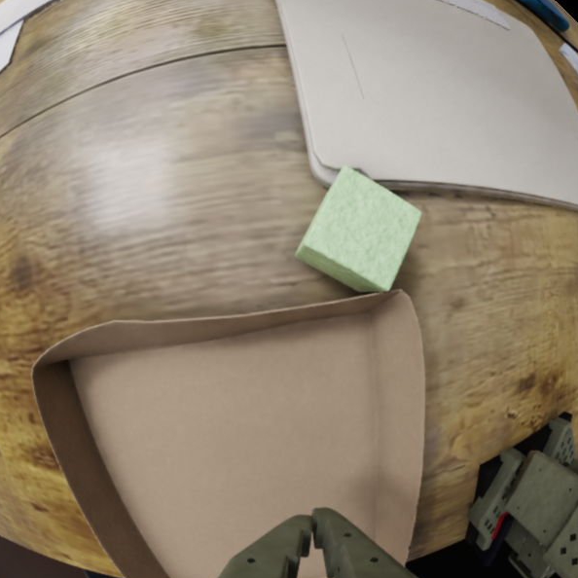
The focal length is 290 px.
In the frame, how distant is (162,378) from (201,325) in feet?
0.137

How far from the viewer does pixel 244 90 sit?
127 mm

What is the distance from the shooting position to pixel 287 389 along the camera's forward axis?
12.3 centimetres

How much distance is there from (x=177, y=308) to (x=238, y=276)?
0.031m

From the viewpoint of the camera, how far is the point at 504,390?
135 millimetres

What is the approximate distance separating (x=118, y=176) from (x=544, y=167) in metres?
0.257

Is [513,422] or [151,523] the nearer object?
[151,523]

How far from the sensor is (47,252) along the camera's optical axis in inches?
4.61

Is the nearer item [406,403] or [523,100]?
[406,403]

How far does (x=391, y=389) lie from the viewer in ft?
0.384

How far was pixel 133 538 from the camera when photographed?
0.353 ft

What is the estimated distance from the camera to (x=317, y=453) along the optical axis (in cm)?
12.4

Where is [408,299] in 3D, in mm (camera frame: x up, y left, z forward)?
(-3, -44, 102)

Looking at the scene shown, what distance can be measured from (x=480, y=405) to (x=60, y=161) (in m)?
0.280

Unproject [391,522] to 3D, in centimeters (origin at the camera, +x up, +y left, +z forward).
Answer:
(-12.4, -5.9, 11.4)

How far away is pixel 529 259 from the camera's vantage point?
0.454 feet
